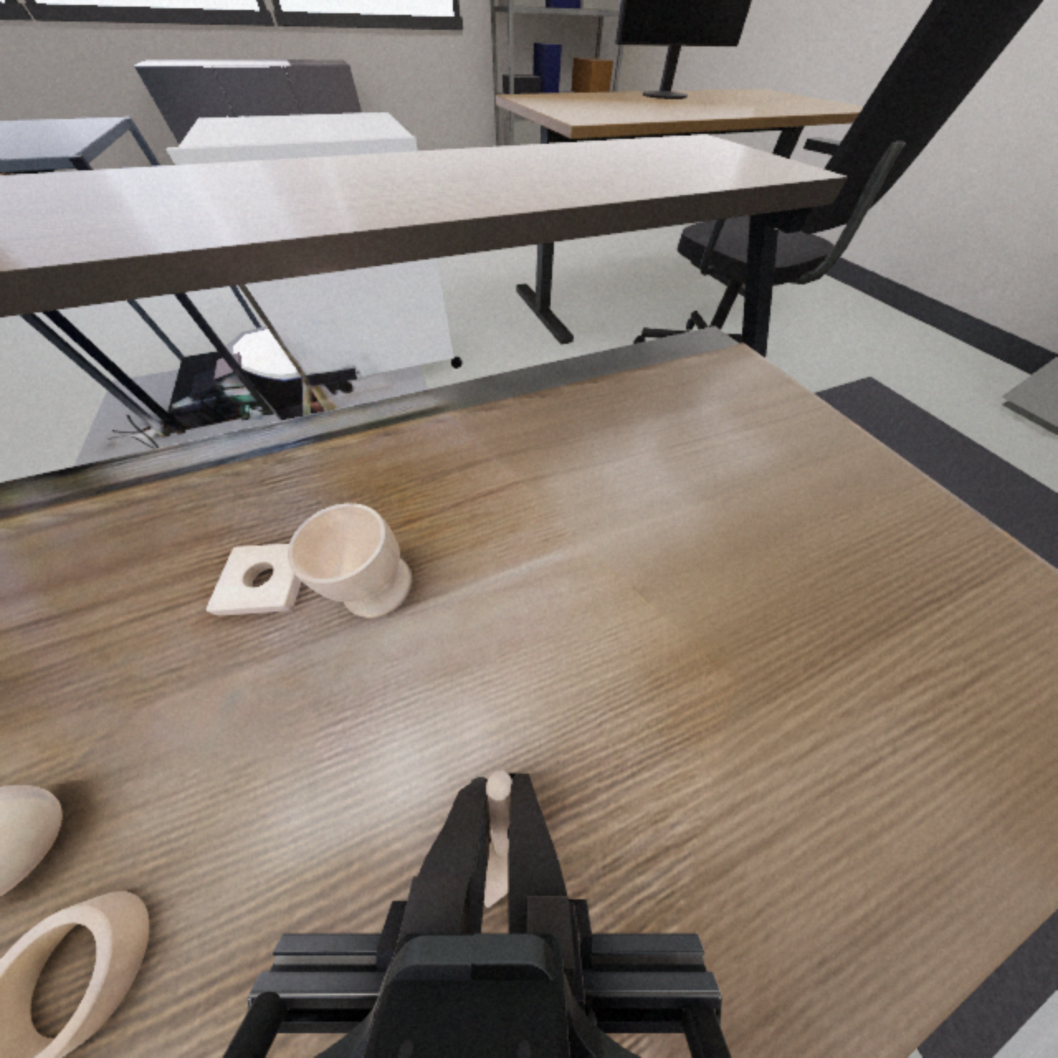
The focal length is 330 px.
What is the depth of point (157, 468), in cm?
26.5
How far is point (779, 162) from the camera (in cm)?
28.3
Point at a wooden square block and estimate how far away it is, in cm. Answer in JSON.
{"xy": [232, 586], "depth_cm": 19.9}
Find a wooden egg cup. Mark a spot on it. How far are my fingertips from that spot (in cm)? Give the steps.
Where the fingertips would meet: at (501, 806), depth ≈ 11.7 cm
Wooden egg cup: at (338, 561), depth ≈ 17.9 cm
Ahead = object depth - fingertip depth = 17.9 - 11.7 = 6.2 cm
Right of the fingertips ≈ -9.3 cm
Down from the fingertips ≈ -8.1 cm
Straight-line distance = sqrt(ahead^2 + right^2 + down^2) = sqrt(6.2^2 + (-9.3)^2 + (-8.1)^2) = 13.8 cm
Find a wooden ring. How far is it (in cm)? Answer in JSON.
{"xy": [121, 934], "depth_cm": 12.3}
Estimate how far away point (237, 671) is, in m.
0.18
